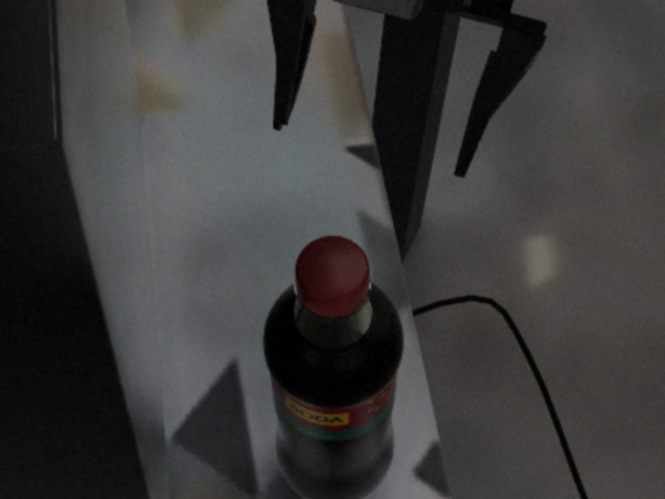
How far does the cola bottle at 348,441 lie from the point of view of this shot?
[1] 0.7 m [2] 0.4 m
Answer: 1
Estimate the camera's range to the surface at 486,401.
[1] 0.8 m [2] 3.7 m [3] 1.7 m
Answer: 3
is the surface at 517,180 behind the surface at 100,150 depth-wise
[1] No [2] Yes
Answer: 2
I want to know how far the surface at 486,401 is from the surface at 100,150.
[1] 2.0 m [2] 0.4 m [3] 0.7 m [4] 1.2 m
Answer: 4
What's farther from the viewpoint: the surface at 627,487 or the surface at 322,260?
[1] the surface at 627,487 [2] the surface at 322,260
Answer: 1
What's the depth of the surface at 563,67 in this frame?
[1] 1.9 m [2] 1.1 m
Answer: 1
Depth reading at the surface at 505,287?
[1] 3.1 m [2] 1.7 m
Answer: 2
